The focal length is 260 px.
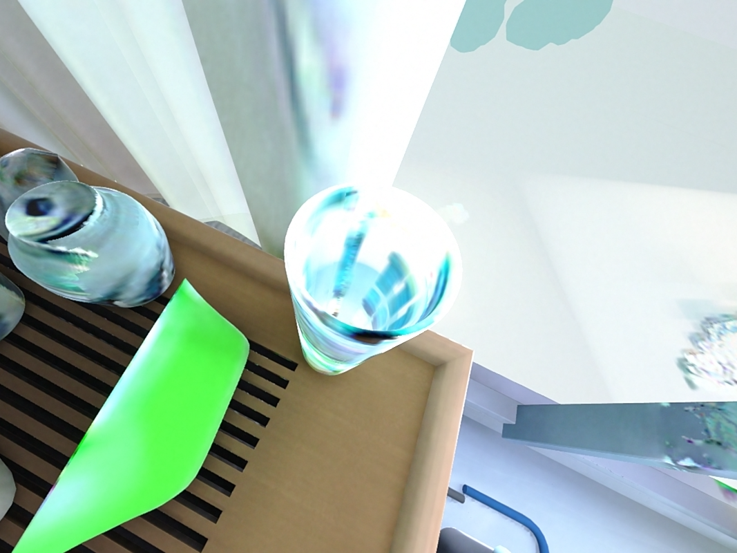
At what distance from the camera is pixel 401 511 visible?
12.7cm

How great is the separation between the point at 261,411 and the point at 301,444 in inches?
1.05

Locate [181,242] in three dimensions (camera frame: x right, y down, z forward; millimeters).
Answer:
(-127, -22, 160)

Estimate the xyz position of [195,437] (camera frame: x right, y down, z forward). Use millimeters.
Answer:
(-71, 65, 97)

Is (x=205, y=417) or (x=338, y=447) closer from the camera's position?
(x=205, y=417)

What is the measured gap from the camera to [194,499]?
0.125m

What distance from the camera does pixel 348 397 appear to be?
145 millimetres

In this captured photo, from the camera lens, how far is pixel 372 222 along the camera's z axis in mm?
81

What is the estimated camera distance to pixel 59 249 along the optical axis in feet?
0.294

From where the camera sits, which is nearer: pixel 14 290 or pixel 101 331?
pixel 14 290

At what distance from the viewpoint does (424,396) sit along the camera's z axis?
0.155 meters

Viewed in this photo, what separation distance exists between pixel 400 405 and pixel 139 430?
119 mm

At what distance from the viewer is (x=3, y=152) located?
0.154m

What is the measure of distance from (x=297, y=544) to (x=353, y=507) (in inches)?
1.13

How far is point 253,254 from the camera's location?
0.161 metres

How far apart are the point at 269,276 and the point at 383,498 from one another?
133mm

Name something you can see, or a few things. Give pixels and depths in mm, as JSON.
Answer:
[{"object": "porcelain jar", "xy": [72, 261], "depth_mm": 92}, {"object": "tumbler", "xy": [362, 244], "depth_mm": 91}]

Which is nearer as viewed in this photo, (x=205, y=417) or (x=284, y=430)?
(x=205, y=417)
